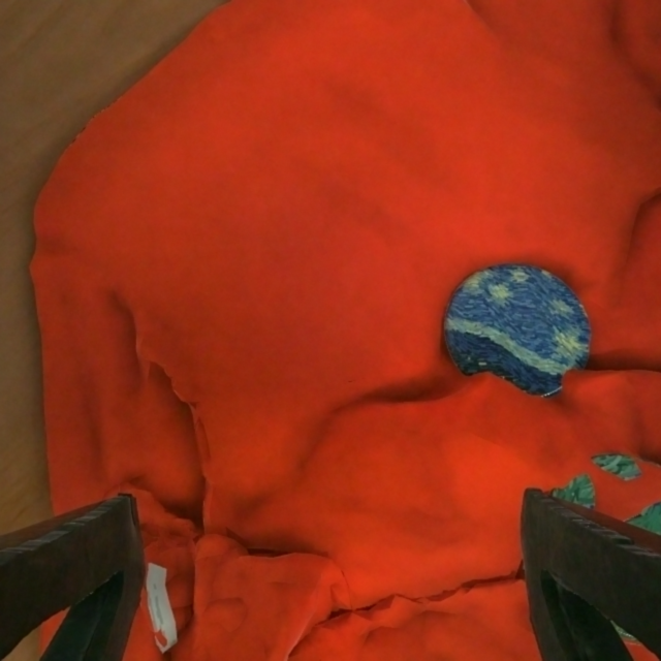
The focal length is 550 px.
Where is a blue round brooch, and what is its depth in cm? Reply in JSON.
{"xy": [516, 323], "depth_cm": 16.3}
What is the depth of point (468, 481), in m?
0.138
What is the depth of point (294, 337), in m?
0.156
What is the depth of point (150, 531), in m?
0.151
